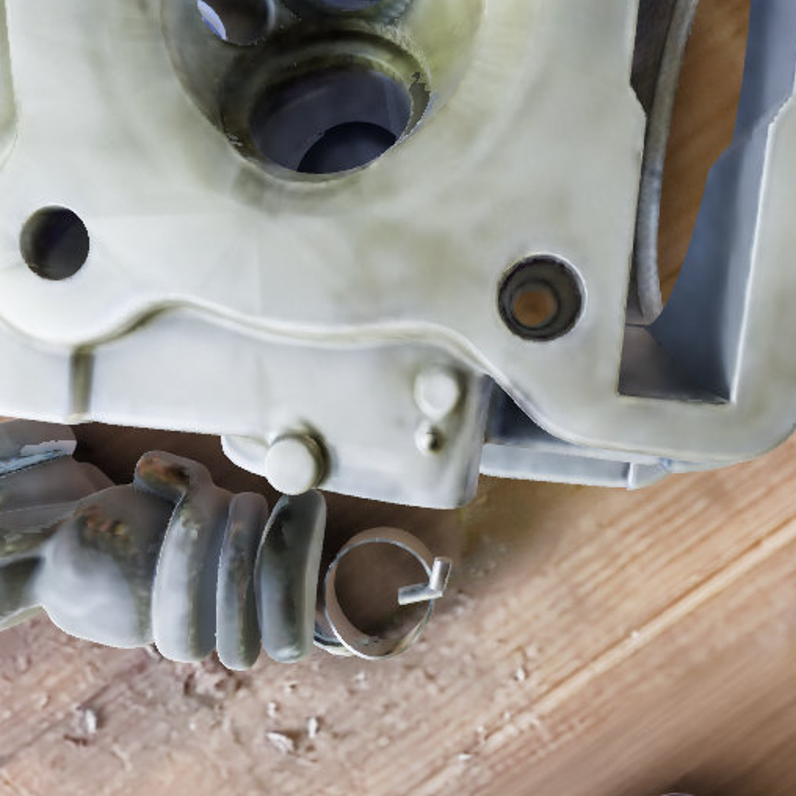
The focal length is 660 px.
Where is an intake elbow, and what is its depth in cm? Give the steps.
Position in the image: (231, 561)
Edge pixels: (167, 658), (191, 460)
Apparent size = √((191 − 167)² + (658 − 460)²) = 199 px
Physical size ≈ 4.2 cm
Distance = focal length × physical size ÷ apparent size = 660 × 4.2 ÷ 199 = 13.9 cm
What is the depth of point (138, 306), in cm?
8.0
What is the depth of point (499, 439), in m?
0.088
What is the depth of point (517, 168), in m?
0.074
